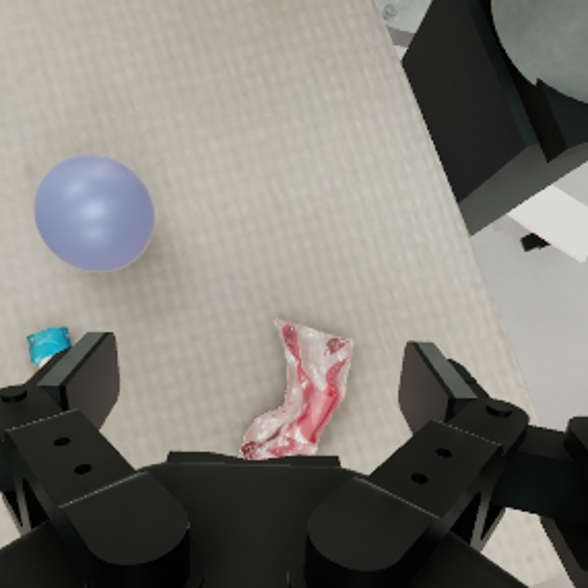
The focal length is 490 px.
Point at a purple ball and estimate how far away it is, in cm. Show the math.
Location: (93, 215)
Endpoints: (53, 253), (133, 173)
Size in pixels = sqrt((133 - 53)^2 + (253 - 173)^2) = 113 px
True size ≈ 6.0 cm
Depth = focal length * true size / size in pixels = 490 * 6.0 / 113 = 26.0 cm
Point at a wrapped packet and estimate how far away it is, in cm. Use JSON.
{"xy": [294, 432], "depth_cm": 28.9}
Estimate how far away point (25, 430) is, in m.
0.082
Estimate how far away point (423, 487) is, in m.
0.071
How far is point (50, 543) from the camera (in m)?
0.068
